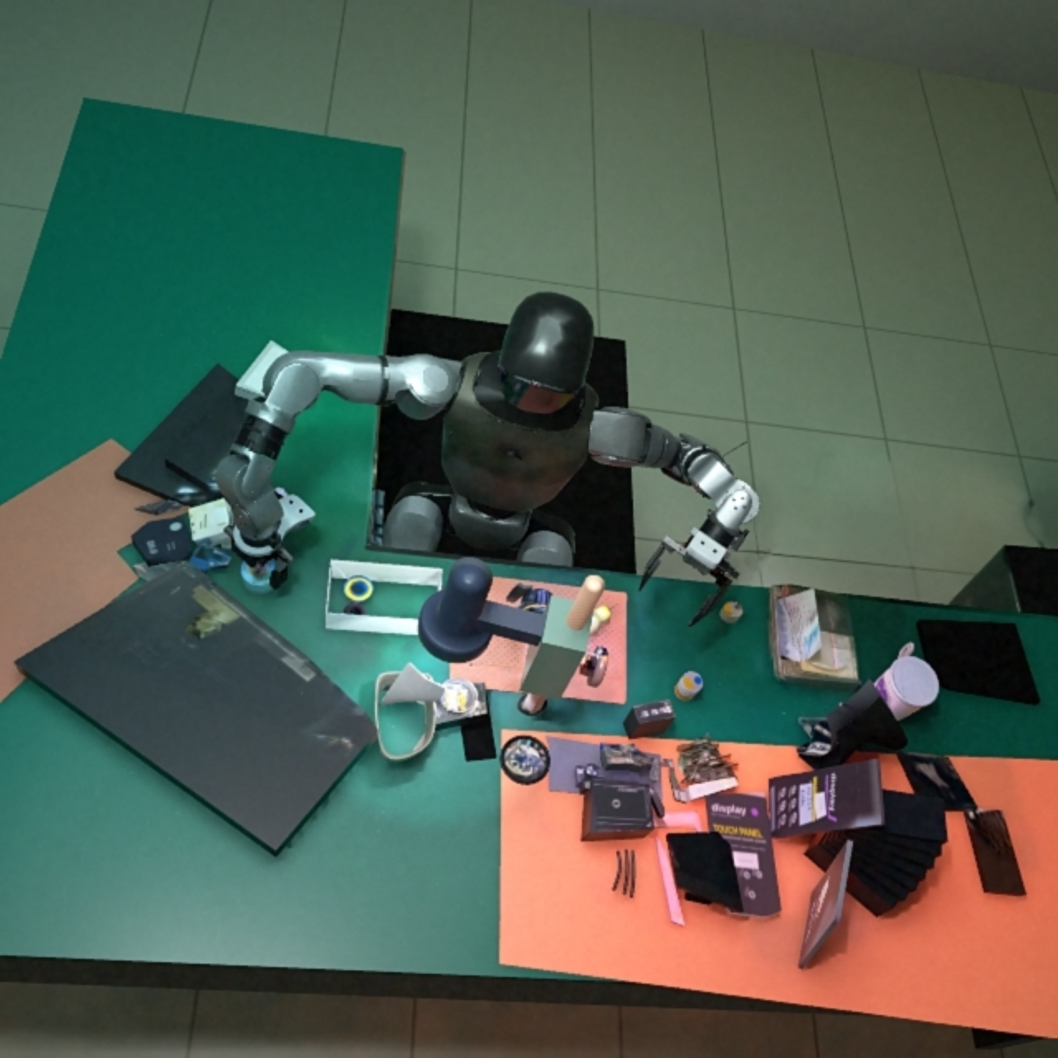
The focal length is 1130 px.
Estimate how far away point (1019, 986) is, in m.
1.587
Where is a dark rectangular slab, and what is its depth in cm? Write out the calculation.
Pixel: (984, 832)
Edges: (982, 810), (1005, 894)
Size in pixels = sqrt((1005 - 982)^2 + (894 - 810)^2) = 87 px
Physical size ≈ 12.2 cm
Distance = focal length * physical size / size in pixels = 1130 * 12.2 / 87 = 158.5 cm
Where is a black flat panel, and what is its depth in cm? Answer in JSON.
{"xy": [951, 642], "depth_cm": 184.9}
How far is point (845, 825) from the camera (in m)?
1.519
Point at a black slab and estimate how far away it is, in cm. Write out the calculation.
Pixel: (706, 873)
Edges: (674, 879), (735, 867)
Size in pixels = sqrt((735 - 674)^2 + (879 - 867)^2) = 62 px
Physical size ≈ 8.9 cm
Distance = focal length * physical size / size in pixels = 1130 * 8.9 / 62 = 162.2 cm
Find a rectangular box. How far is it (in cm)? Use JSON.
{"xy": [827, 668], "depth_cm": 175.5}
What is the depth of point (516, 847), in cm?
155.0
